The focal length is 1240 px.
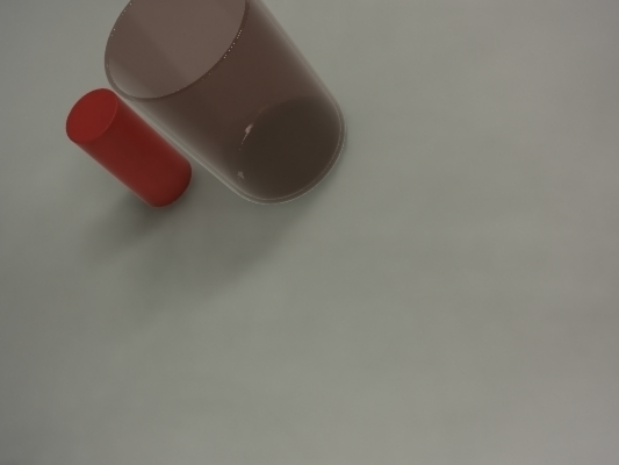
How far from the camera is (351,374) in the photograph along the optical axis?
0.479 m

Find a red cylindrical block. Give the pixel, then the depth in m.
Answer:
(103, 121), 0.527 m

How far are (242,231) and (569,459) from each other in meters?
0.185

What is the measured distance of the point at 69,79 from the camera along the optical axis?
2.130 feet

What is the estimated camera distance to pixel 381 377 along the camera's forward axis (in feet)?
1.548

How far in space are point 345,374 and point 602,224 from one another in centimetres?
11.2

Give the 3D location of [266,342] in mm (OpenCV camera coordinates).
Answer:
(-17, 45, 506)

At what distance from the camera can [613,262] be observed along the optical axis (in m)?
0.447

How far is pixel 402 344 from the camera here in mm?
474

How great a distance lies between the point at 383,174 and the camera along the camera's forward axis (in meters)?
0.517

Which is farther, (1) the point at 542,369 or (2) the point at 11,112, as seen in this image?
(2) the point at 11,112

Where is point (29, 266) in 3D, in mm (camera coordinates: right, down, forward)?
(-134, 16, 596)

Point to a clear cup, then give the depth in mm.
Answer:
[283,117], 493 mm

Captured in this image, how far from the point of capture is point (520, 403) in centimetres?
43.9

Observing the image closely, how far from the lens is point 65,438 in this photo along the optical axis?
0.534m

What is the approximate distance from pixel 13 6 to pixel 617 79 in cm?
36.9

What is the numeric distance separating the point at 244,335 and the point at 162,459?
6.0cm

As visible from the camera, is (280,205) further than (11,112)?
No

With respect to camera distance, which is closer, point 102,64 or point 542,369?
point 542,369
